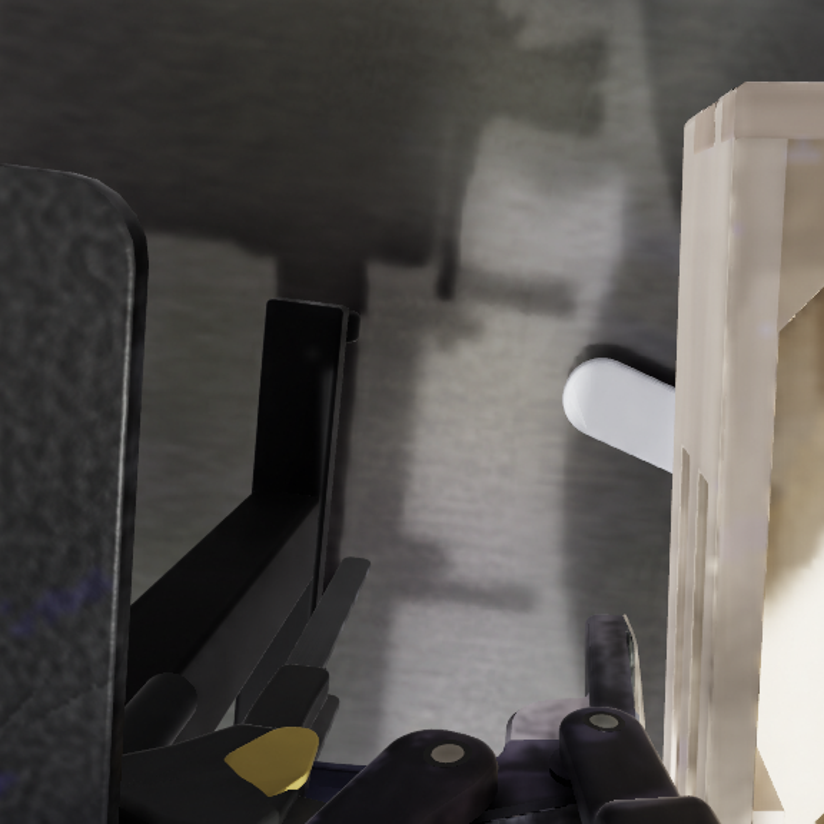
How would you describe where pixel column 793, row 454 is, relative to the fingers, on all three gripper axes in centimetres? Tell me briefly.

Go 2.3 cm right, 2.7 cm up and 4.7 cm forward.

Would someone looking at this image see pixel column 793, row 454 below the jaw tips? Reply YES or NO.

NO.

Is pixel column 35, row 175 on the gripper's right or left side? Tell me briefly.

Left, that's it.

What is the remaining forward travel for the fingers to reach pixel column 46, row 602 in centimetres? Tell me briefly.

3.5 cm forward.

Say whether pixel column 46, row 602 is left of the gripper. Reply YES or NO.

YES

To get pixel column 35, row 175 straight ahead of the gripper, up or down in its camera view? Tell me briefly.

In the picture, up.

